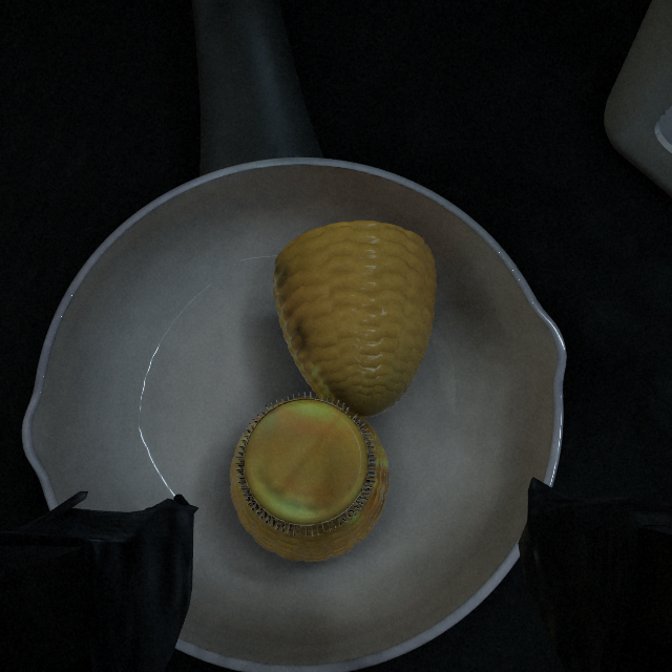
Can you estimate how far the surface at (x=536, y=573) is from the yellow corn at (x=332, y=464)? -> 56mm
I'd like the distance from the camera to the surface at (x=158, y=224). -> 163mm
distance camera the yellow corn at (x=332, y=464) -> 130mm
Estimate depth: the surface at (x=646, y=508). -> 68mm
How far off is the surface at (x=394, y=420) from whoever took this picture? -> 172mm
Relative to the camera, is the surface at (x=536, y=573) farther off than the surface at (x=89, y=479)? -> No
Give me the range from the camera to the surface at (x=155, y=436). -> 168mm
